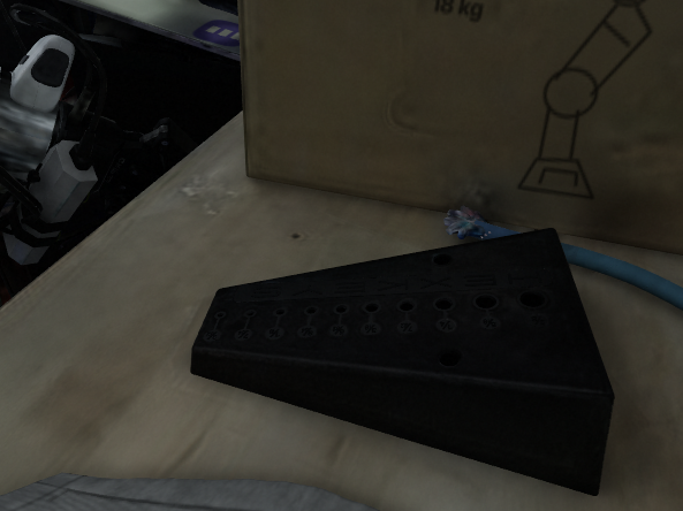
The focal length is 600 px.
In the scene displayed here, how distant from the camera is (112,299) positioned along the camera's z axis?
0.354m

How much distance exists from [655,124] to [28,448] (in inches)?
14.94

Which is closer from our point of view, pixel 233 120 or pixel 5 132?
pixel 5 132

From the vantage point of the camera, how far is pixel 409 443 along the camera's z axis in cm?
27.5

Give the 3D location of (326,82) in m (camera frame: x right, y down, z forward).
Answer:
(-0.010, -0.118, 0.411)

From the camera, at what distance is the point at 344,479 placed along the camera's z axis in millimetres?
260

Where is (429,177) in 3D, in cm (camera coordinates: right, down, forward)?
(6.3, -5.6, 42.9)

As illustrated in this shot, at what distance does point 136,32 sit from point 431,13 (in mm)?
867

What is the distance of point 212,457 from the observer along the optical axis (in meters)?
0.268

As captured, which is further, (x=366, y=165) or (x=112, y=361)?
(x=366, y=165)

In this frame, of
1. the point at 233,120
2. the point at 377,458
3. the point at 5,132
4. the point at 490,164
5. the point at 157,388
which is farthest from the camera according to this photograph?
the point at 233,120

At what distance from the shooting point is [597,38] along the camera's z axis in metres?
0.344

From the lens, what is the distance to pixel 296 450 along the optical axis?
0.271 m

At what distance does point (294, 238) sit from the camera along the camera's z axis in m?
0.411

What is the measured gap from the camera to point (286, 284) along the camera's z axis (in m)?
0.335

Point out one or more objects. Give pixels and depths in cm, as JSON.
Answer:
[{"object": "black wedge block", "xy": [456, 374], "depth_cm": 26.1}]

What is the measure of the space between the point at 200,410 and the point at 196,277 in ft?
0.345

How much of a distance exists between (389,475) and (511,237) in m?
0.152
